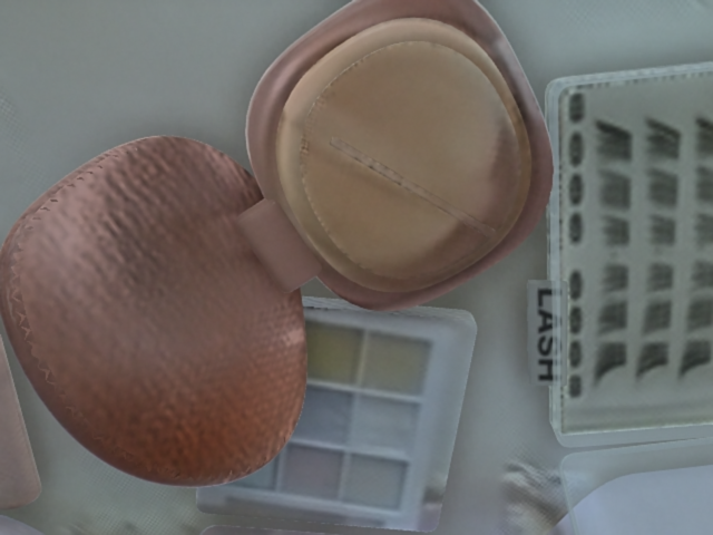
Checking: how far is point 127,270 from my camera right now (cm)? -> 13.8
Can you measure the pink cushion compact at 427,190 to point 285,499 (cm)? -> 10.9
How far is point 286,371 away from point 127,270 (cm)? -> 4.8
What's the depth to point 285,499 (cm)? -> 20.1
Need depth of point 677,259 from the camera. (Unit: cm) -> 17.7
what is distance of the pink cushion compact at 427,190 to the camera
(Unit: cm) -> 14.8
